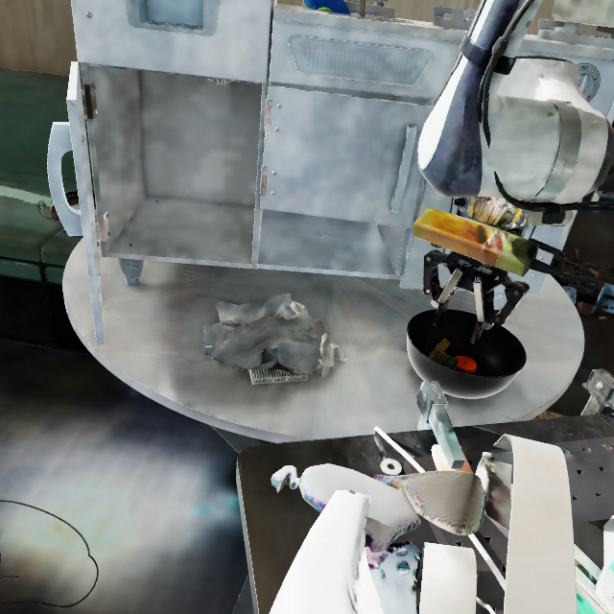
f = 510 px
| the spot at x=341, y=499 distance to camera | 14 inches |
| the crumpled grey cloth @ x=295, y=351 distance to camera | 28 inches |
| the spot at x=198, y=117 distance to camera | 39 inches |
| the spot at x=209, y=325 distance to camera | 32 inches |
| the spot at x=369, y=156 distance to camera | 30 inches |
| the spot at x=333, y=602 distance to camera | 11 inches |
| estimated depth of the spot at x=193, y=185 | 42 inches |
